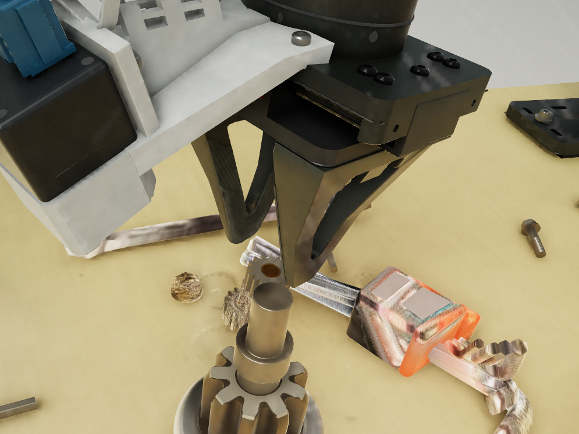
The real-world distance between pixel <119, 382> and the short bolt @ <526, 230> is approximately 25.5 cm.
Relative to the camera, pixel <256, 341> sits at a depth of 14.1 cm.
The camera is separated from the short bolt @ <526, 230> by 36.4 cm.
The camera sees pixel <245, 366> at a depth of 14.4 cm.
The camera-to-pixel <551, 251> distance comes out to 35.9 cm.
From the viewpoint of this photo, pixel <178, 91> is 15.6 cm away.
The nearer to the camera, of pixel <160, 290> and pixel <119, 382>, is pixel <119, 382>.
